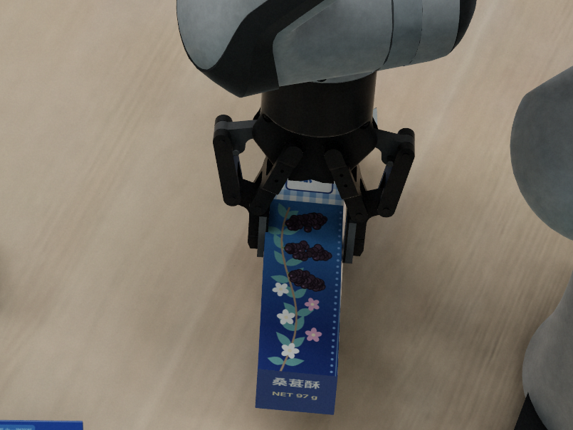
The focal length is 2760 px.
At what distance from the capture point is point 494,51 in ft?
6.868

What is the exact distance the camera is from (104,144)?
202.5 centimetres

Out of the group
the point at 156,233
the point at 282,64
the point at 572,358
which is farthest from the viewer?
the point at 156,233

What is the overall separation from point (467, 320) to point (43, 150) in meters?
0.334

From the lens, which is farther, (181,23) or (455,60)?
(455,60)

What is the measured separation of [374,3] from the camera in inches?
64.44

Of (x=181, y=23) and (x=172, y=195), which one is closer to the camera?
(x=181, y=23)

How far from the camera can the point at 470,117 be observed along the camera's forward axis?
2059mm

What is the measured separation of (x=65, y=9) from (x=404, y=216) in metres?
0.309

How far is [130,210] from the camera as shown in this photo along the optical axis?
1.996 m

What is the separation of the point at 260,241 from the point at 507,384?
203 millimetres

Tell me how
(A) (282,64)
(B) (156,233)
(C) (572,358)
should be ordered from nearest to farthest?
(A) (282,64) < (C) (572,358) < (B) (156,233)

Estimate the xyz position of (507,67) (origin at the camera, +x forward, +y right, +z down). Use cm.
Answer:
(208.6, 16.7, -11.2)

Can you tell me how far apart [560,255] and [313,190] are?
203 millimetres

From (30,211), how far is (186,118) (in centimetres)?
14.0

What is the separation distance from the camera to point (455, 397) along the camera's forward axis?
1928 millimetres

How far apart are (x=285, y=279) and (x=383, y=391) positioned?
0.120 m

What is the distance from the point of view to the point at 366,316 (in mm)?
1960

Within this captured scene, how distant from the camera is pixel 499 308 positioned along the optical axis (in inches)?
77.56

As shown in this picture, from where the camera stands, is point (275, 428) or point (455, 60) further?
point (455, 60)

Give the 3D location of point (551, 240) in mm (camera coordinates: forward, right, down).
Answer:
(2004, 192, 19)

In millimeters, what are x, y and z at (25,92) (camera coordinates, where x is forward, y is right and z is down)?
(2046, -193, -91)

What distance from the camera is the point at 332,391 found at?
6.054 feet
